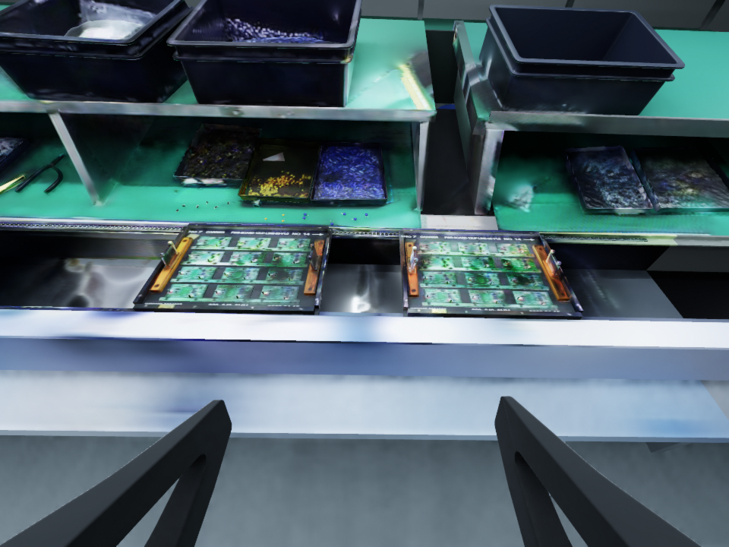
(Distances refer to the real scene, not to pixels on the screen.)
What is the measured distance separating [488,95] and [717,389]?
2.576 feet

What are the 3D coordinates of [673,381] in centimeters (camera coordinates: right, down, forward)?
(66.1, 23.0, 60.8)

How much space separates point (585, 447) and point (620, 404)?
26.53 inches

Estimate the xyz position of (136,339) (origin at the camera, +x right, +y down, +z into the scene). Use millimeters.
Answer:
(-362, 105, 513)

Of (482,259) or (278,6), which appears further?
(278,6)

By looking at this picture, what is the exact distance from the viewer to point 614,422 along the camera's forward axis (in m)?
0.560

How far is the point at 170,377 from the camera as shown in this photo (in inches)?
25.51

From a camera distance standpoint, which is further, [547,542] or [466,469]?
[466,469]

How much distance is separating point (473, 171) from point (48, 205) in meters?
0.997

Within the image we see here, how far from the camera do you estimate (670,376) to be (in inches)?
21.70

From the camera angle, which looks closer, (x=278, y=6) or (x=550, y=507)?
(x=550, y=507)

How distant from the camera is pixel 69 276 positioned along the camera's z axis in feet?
2.505

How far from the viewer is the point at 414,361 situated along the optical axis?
0.537 m

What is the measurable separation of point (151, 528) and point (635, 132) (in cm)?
165.2

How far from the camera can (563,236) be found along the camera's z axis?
682 mm

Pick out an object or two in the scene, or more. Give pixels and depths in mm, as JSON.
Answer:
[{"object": "black crate", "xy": [618, 67], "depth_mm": 523}, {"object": "yellow parts bin", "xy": [289, 181], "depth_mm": 769}, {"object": "black board rack", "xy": [189, 238], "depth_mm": 670}]

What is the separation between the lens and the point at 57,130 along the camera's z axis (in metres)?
0.664

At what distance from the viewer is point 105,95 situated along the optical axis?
62.6 cm
